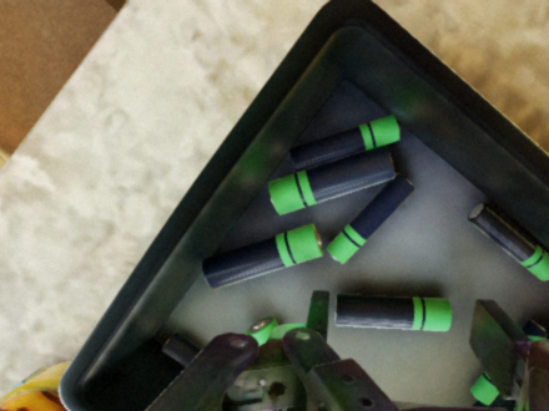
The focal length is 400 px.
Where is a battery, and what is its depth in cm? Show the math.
Position in the image: (347, 311)
Edges: (335, 309), (451, 315)
Size in pixels = √((451 − 335)² + (315 − 309)²) = 116 px
Real size ≈ 4.9 cm
Distance from the camera = focal length × real size / size in pixels = 400 × 4.9 / 116 = 16.9 cm
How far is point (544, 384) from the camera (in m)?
0.095
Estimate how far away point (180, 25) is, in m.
0.161
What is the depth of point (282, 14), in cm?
15.9
